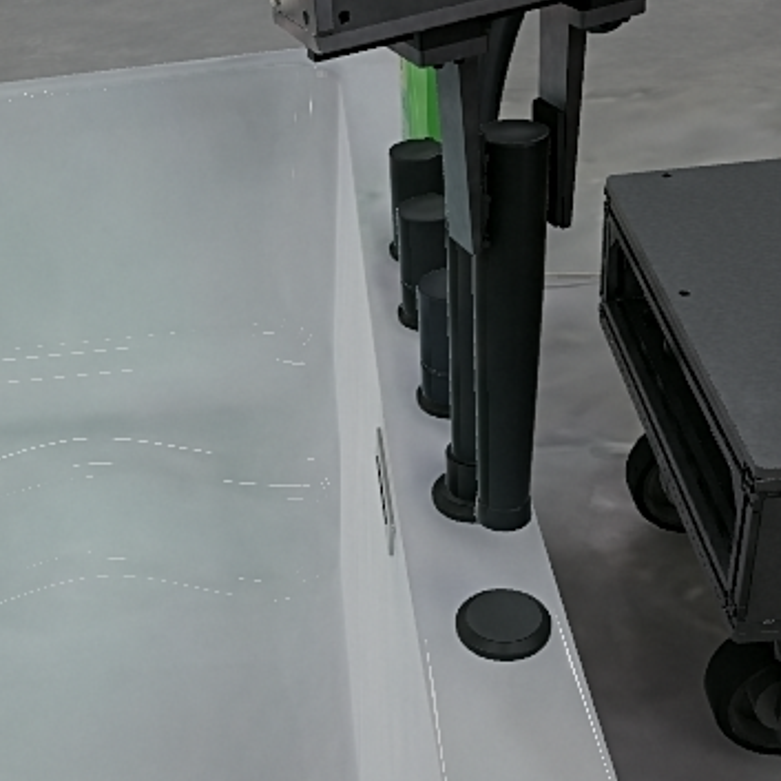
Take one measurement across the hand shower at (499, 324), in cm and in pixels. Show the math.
Physical size ≈ 2.7 cm
Endpoints: (473, 323), (541, 326)
Apparent size = √((541 − 473)² + (326 − 323)²) = 68 px
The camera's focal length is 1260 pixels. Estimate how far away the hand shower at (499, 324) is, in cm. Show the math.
Distance from the camera = focal length × physical size ÷ apparent size = 1260 × 2.7 ÷ 68 = 50.0 cm
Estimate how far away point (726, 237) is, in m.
1.186
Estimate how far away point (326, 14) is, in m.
0.407
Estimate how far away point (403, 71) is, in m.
0.940
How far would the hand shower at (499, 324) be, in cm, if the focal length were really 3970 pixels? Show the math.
Distance from the camera = focal length × physical size ÷ apparent size = 3970 × 2.7 ÷ 68 = 157.6 cm
